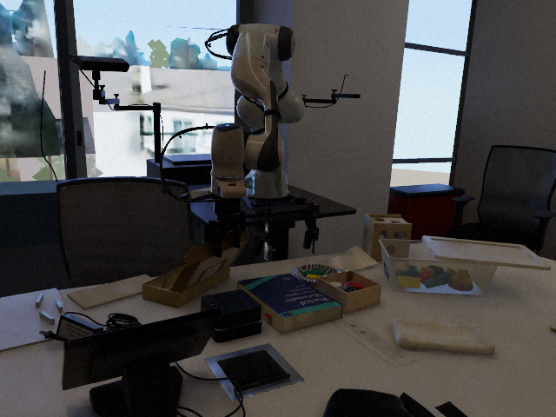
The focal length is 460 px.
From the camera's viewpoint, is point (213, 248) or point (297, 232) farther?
point (297, 232)

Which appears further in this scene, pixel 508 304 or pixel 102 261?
pixel 102 261

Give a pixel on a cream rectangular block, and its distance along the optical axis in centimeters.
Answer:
(434, 339), 108.1 centimeters

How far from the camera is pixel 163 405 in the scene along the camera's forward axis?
785 mm

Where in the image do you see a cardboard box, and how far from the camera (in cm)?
(193, 274), 120.5 cm

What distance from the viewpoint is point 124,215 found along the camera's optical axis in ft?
5.334

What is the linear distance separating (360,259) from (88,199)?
0.958 meters

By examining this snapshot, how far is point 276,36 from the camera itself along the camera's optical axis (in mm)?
1377

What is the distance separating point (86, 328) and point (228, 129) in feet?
1.865

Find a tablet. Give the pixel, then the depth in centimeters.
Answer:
[126,395], 80.0 centimeters

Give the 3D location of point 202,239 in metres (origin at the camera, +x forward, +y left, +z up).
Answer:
(2.489, 0.407, -0.167)

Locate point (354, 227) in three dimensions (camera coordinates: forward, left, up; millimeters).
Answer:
(3095, -512, -126)

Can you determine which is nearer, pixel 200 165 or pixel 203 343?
pixel 203 343

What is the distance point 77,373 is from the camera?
0.770 m

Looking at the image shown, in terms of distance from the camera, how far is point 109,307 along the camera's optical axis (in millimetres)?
1224

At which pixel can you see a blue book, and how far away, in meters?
(283, 306), 1.173 meters

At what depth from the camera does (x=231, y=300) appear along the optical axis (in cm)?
113.8

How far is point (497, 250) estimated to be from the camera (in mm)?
1463

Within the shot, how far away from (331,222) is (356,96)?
1044 mm

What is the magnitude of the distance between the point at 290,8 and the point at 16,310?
82.47 inches

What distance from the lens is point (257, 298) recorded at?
1214 mm

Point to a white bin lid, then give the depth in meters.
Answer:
(499, 249), 1.473 meters
